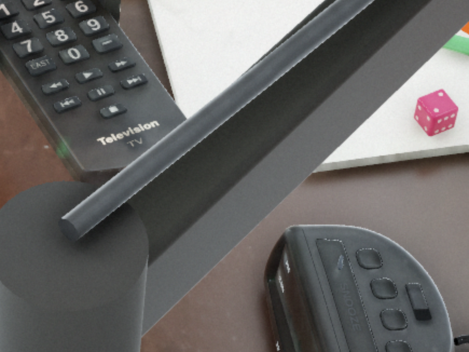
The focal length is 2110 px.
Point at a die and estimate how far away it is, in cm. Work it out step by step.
Pixel: (431, 113)
Endpoints: (415, 120), (455, 104)
Span in pixels = sqrt((455 - 415)^2 + (120 - 104)^2) = 43 px
Physical span ≈ 2.0 cm
Depth = focal length * physical span / span in pixels = 2110 * 2.0 / 43 = 98.1 cm
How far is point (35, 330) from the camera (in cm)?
33.5
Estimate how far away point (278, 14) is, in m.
0.979
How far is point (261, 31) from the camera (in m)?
0.972
